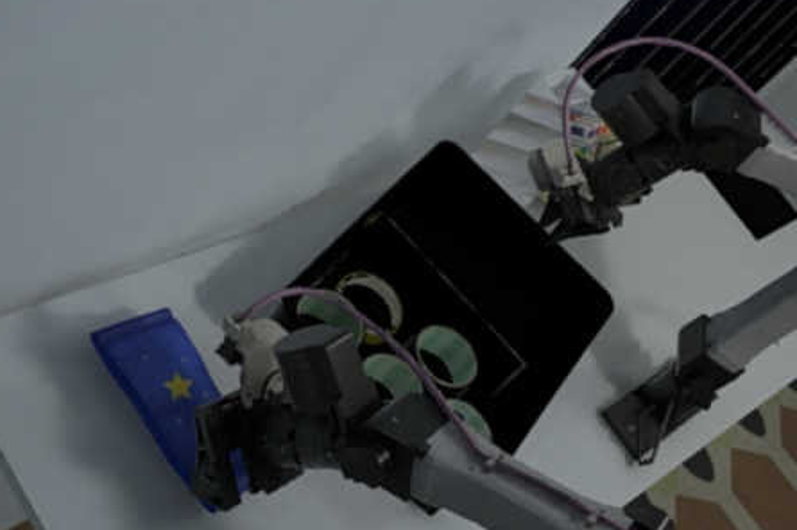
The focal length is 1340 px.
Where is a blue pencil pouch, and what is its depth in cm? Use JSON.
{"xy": [142, 369], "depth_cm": 132.6}
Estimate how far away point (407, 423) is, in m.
1.138
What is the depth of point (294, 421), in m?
1.212
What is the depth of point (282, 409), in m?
1.235
